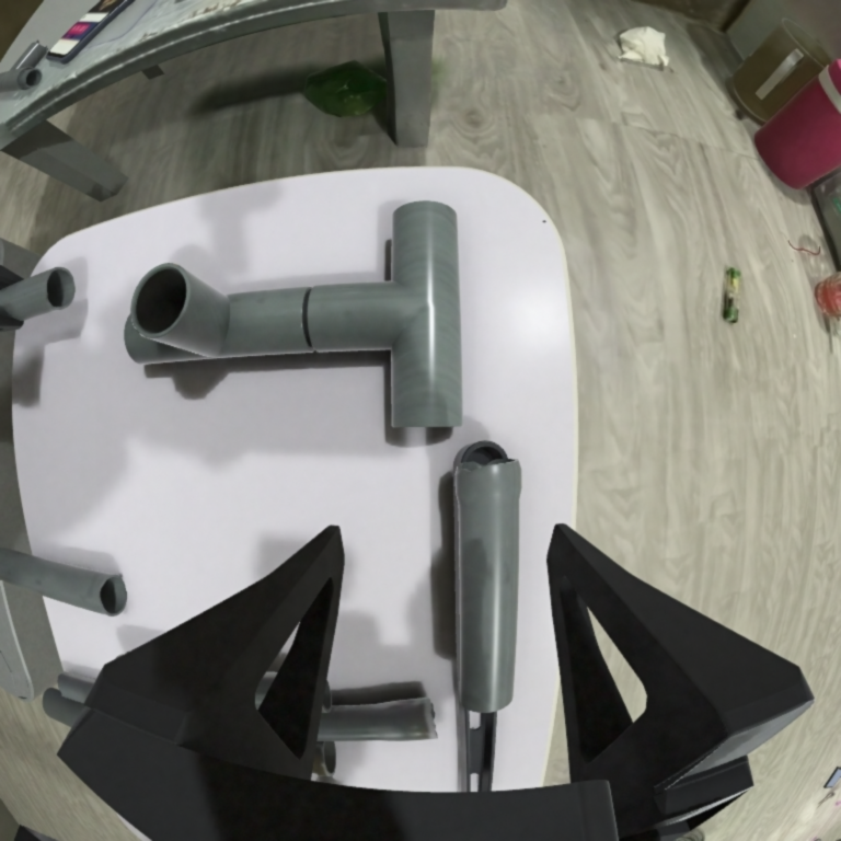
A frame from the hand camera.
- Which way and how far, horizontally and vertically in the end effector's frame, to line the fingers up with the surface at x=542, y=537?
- Right by 52 mm, down by 62 mm
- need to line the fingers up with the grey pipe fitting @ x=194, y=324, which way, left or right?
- Left
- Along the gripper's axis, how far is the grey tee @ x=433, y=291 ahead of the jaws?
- Approx. 92 mm
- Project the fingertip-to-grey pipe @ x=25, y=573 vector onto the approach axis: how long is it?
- Approx. 18 mm
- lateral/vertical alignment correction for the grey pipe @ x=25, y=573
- Left by 283 mm, down by 97 mm
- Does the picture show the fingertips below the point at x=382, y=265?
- Yes
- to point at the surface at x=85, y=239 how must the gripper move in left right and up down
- Left by 254 mm, up by 100 mm
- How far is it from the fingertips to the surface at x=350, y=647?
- Approx. 133 mm
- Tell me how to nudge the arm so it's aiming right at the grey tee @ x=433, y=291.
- Left by 5 mm, up by 51 mm
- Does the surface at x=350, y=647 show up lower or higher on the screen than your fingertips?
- Lower
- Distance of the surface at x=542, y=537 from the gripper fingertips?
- Approx. 105 mm
